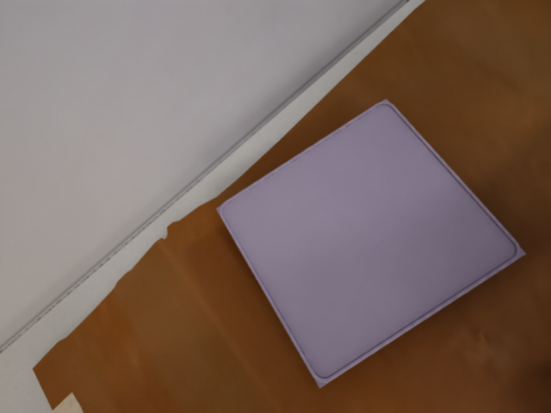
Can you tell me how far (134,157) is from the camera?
0.885 ft

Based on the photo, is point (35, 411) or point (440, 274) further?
point (35, 411)

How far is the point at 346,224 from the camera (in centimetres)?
25.1

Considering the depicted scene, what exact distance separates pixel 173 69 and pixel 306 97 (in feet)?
0.494

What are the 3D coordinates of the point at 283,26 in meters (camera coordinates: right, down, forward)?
(0.006, -0.135, 0.275)

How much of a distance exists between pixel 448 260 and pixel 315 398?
0.139 m

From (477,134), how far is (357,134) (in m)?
0.114

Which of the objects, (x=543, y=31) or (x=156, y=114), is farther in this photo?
(x=543, y=31)

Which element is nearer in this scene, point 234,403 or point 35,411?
point 234,403

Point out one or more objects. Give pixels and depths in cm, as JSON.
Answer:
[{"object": "light purple box", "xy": [362, 188], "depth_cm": 25.6}]

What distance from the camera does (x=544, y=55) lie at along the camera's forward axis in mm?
316

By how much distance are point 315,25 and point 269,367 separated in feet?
0.903

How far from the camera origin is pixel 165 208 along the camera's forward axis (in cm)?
34.6

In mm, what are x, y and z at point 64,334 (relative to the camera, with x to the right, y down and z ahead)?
(-188, 113, 325)

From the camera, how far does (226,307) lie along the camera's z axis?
301mm

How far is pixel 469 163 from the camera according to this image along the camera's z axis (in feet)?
0.984

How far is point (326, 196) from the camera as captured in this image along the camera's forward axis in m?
0.259

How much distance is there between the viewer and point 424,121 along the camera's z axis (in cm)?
31.8
